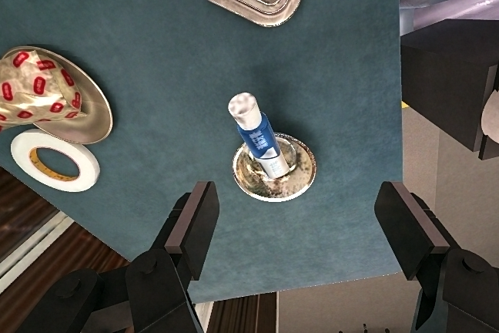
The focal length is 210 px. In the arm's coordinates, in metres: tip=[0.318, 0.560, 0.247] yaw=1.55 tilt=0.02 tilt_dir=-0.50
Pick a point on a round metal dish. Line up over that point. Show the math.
Round metal dish: pixel (89, 92)
Going straight down, the gripper lands at: (287, 80)
Gap right in the picture: about -0.280 m
Gap up in the picture: about -0.017 m
Picture right, in the arm's axes = (cos(yaw), sin(yaw)) = (cos(1.55), sin(1.55)) = (0.021, 1.000)
Picture up, in the arm's axes = (-sin(yaw), cos(yaw)) = (-1.000, 0.021)
Move = gap right * picture right + gap up * picture up = -0.280 * (0.021, 1.000) + (-0.017) * (-1.000, 0.021) = (0.011, -0.280) m
Target = tip + move = (0.318, 0.560) + (0.011, -0.280) = (0.329, 0.280) m
Distance to move = sqrt(0.011^2 + (-0.280)^2) = 0.280 m
Lined up already (within 0.02 m)? 0.280 >= 0.02, so no
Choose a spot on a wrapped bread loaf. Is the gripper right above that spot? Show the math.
Wrapped bread loaf: pixel (31, 82)
Going straight down, the gripper lands at: (287, 80)
Gap right in the picture: about -0.305 m
Gap up in the picture: about 0.008 m
Picture right, in the arm's axes = (cos(yaw), sin(yaw)) = (cos(1.55), sin(1.55)) = (0.021, 1.000)
Picture up, in the arm's axes = (-sin(yaw), cos(yaw)) = (-1.000, 0.021)
Move = gap right * picture right + gap up * picture up = -0.305 * (0.021, 1.000) + 0.008 * (-1.000, 0.021) = (-0.014, -0.305) m
Target = tip + move = (0.318, 0.560) + (-0.014, -0.305) = (0.304, 0.255) m
Distance to move = sqrt((-0.014)^2 + (-0.305)^2) = 0.305 m
Lined up (within 0.02 m)? 0.305 >= 0.02, so no
